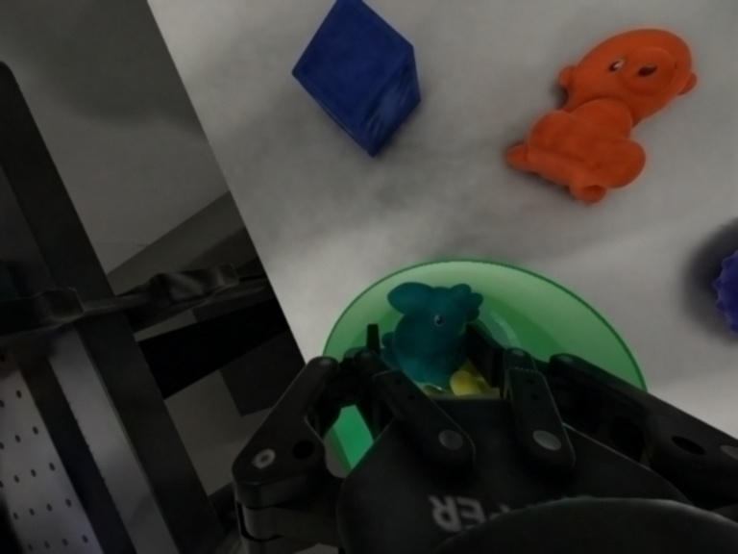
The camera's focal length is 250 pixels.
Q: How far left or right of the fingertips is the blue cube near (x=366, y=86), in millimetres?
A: It's 36 millimetres left.
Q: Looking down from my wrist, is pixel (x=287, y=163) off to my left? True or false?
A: True.
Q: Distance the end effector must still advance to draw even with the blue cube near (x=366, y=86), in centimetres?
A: About 0.9 centimetres along the axis.
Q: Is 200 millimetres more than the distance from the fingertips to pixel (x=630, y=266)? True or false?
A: True.
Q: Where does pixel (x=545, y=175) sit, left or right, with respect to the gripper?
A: Pretty sure it's right.
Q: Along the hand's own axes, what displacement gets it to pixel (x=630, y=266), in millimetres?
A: It's 137 millimetres right, 45 millimetres up and 5 millimetres forward.
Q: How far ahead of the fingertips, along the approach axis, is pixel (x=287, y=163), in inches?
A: That'd be 3.2 inches.
